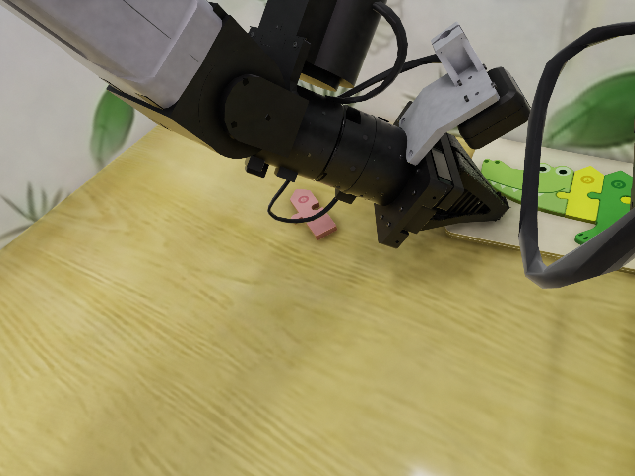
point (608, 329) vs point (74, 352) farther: point (74, 352)
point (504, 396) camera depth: 30.7 cm
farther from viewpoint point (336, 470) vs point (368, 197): point (368, 197)
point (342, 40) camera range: 30.5 cm
